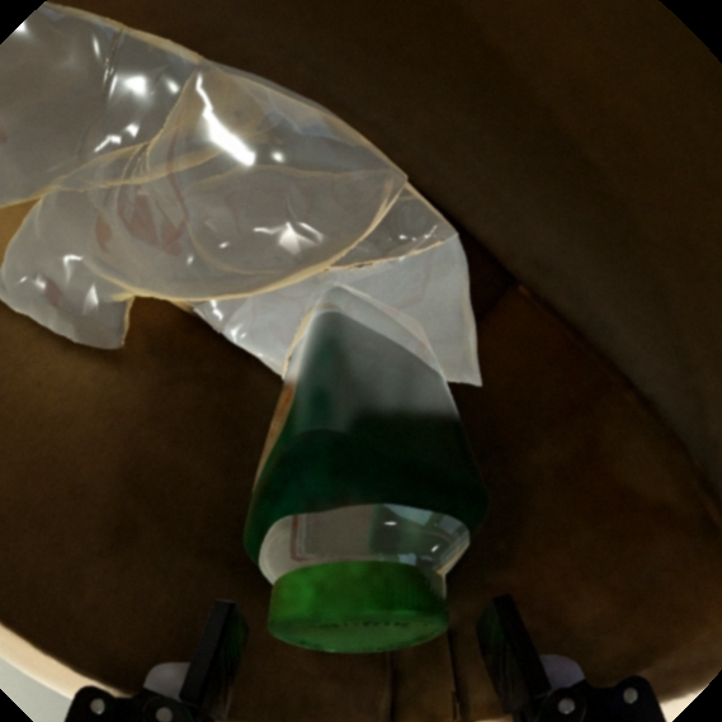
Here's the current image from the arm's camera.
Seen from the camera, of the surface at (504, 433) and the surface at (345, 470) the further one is the surface at (504, 433).
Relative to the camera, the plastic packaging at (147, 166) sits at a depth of 6.2 centimeters.
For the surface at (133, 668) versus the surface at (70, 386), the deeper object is the surface at (70, 386).
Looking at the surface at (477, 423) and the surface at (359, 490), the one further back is the surface at (477, 423).
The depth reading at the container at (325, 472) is 8.6 centimeters.
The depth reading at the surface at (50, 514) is 7.8 centimeters.
